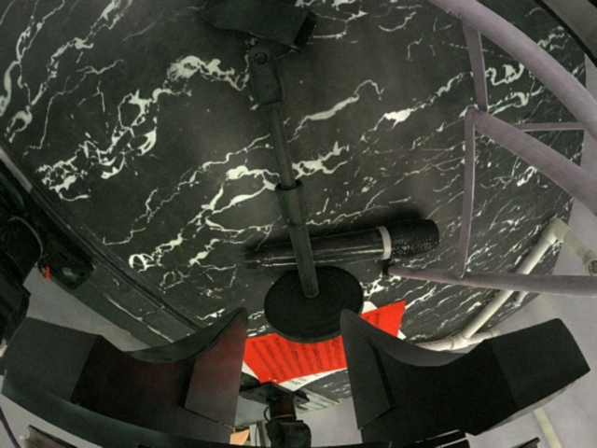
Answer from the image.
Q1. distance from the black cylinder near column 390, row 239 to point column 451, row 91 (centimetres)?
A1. About 17.0 centimeters

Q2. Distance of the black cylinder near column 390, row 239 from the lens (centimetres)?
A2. About 28.8 centimeters

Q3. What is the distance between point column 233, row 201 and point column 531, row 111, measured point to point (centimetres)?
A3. About 38.4 centimeters

